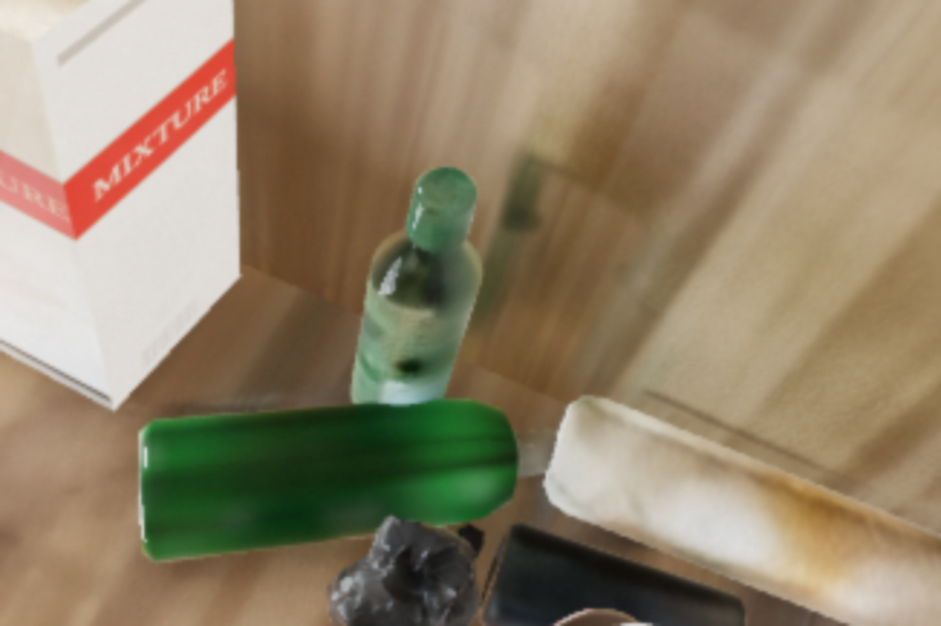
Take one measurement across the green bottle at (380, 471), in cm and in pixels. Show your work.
Actual span ≈ 13.5 cm
Endpoints: (138, 492), (553, 457)
Apparent span = √((553 - 138)² + (492 - 457)²) = 416 px
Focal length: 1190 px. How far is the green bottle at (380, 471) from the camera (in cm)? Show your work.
Depth = focal length · actual span / apparent span = 1190 · 13.5 / 416 = 38.6 cm
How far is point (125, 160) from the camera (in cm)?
31.9
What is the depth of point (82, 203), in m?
0.311
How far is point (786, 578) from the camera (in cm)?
41.8
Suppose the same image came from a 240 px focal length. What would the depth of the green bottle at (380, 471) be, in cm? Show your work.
Depth = focal length · actual span / apparent span = 240 · 13.5 / 416 = 7.8 cm
